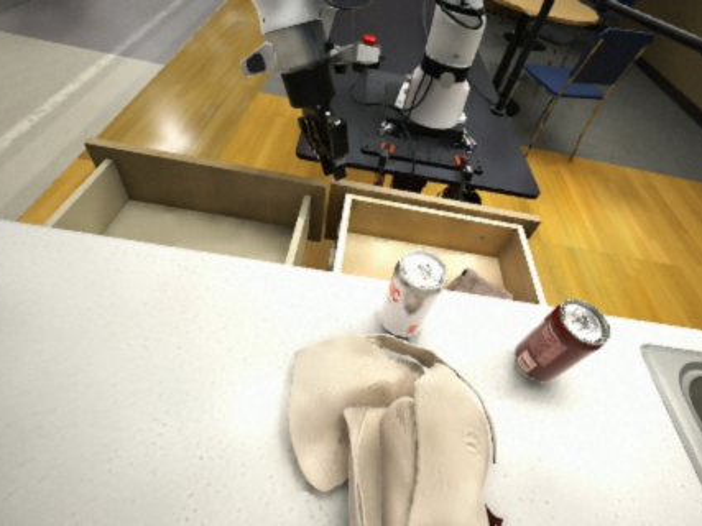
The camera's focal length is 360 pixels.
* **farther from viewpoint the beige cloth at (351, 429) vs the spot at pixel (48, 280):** spot at pixel (48, 280)
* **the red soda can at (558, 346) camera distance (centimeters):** 37
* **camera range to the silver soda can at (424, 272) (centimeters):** 38
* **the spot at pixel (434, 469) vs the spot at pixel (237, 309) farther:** spot at pixel (237, 309)
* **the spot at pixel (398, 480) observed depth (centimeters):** 30
